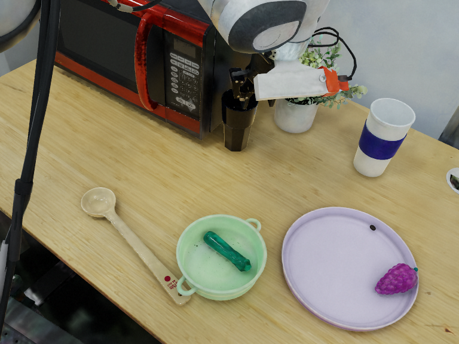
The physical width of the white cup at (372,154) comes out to 8.3 centimetres.
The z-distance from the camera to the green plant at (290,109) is 96.8 centimetres.
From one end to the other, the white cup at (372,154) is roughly 17.3 centimetres.
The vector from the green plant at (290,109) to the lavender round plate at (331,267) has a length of 37.2 centimetres.
